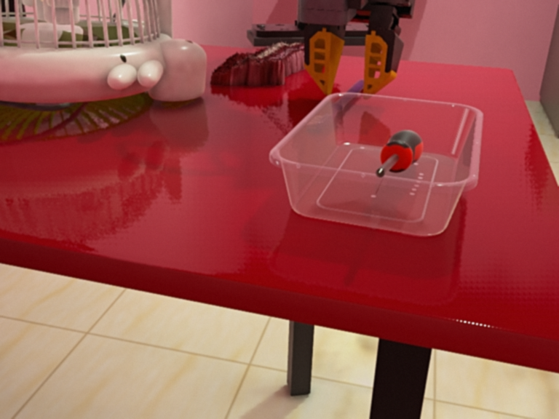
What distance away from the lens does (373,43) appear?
0.551m

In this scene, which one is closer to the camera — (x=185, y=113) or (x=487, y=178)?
(x=487, y=178)

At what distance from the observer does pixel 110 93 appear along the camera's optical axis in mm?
514

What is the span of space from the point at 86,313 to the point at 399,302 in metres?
1.326

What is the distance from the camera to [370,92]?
569 millimetres

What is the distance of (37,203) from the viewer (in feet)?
1.213

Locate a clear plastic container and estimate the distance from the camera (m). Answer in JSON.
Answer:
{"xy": [329, 174], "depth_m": 0.329}

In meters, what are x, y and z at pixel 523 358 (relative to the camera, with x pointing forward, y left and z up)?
(0.267, -0.109, -0.067)

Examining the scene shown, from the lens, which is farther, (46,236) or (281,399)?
(281,399)

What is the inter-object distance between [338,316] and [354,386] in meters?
1.040

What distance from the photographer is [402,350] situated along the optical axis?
1.105 feet

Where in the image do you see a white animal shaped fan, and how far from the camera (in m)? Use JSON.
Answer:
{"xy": [75, 55], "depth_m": 0.484}

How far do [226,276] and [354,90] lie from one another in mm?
364

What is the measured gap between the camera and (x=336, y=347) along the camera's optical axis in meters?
1.382

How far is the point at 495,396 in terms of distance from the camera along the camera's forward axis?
4.102 feet

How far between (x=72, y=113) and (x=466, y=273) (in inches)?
15.31

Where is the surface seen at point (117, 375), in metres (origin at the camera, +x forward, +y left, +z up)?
(1.278, 0.347, -0.357)

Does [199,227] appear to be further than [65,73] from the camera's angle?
No

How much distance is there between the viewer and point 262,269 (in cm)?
30.6

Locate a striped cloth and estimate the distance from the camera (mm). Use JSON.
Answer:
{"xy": [287, 56], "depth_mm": 698}
